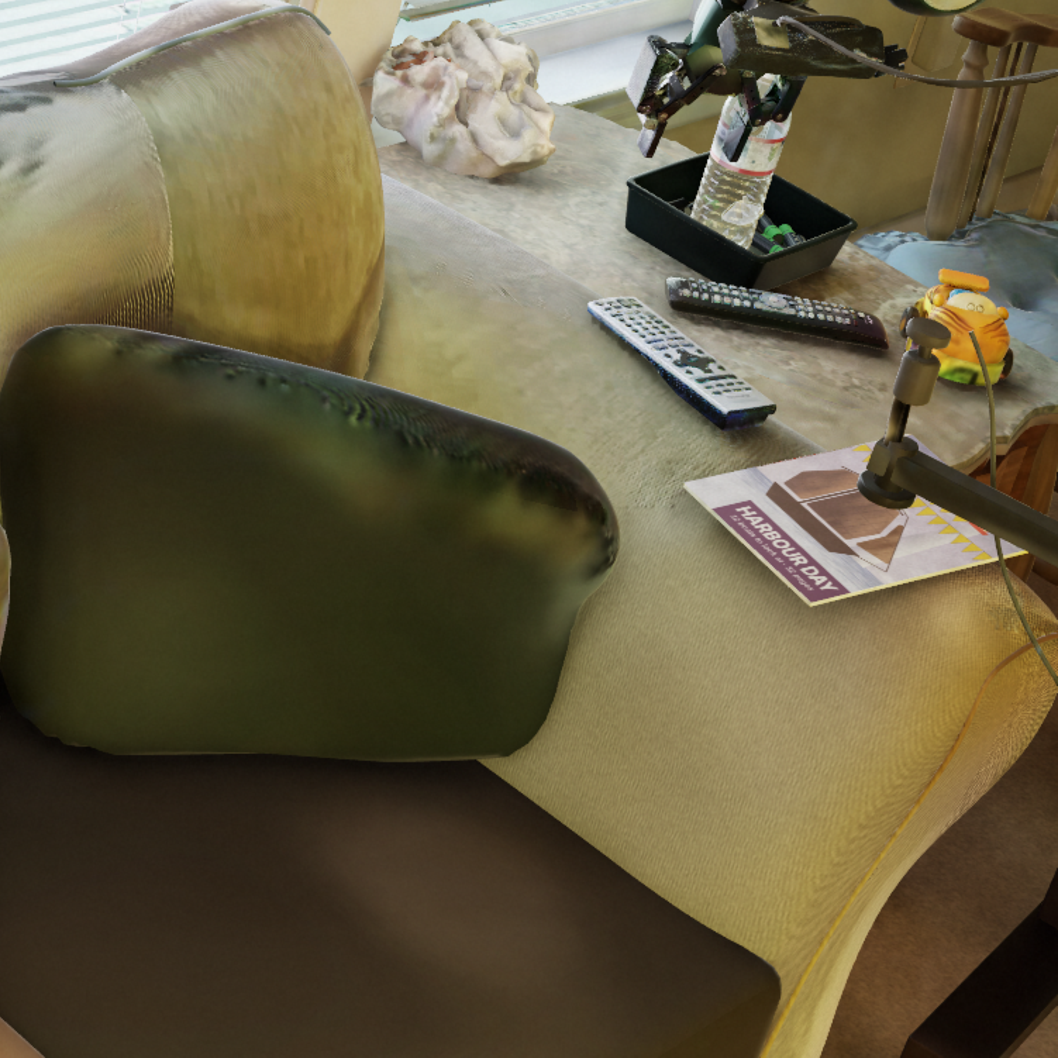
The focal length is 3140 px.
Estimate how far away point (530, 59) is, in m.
3.064
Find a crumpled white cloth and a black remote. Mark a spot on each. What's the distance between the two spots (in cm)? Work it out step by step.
Crumpled white cloth: at (454, 128), depth ≈ 302.6 cm
Black remote: at (700, 296), depth ≈ 288.3 cm
Difference across the image ≈ 28.0 cm
Depth difference = 302.6 - 288.3 = 14.3 cm
Total distance = √(difference across the image² + depth difference²) = √(28.0² + 14.3²) = 31.4 cm
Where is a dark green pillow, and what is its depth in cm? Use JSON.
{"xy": [190, 475], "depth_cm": 218.6}
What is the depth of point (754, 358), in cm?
284.9
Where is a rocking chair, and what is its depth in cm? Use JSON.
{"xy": [958, 202], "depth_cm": 339.6}
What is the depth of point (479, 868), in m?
2.308
